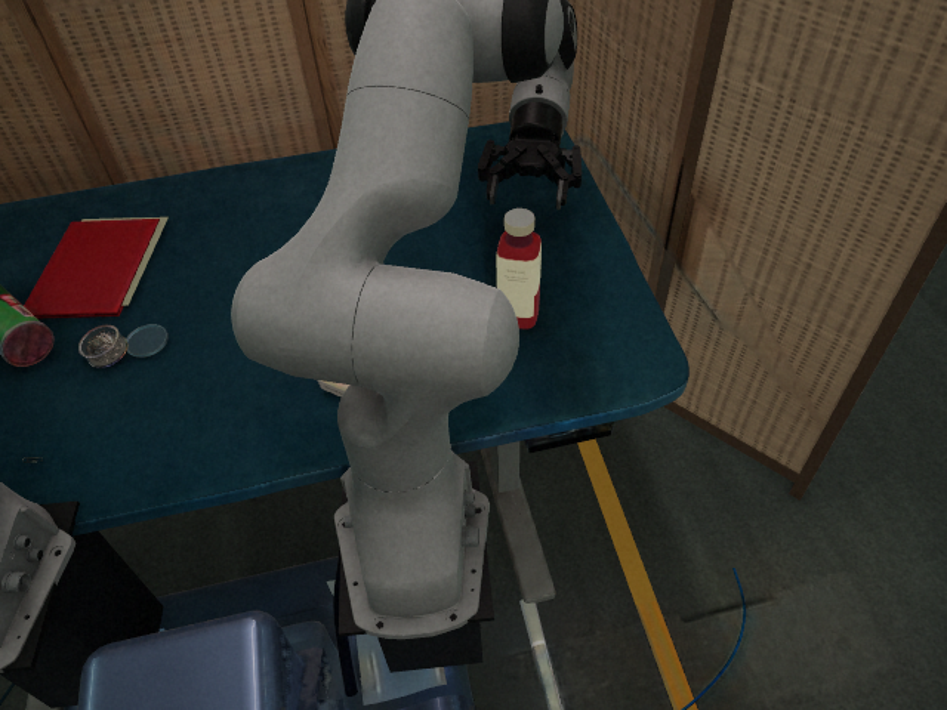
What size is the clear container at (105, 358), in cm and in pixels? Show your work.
Actual size ≈ 5.8 cm
Edges: (87, 360), (119, 331)
Size in pixels = √((119 − 87)² + (360 − 331)²) = 43 px
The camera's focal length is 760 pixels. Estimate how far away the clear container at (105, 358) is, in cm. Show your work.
Distance from the camera = focal length × actual size / size in pixels = 760 × 5.8 / 43 = 102.5 cm
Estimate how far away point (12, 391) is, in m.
1.07
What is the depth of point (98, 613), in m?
1.00
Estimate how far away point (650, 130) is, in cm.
143.7
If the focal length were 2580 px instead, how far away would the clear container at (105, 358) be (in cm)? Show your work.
Distance from the camera = focal length × actual size / size in pixels = 2580 × 5.8 / 43 = 348.0 cm
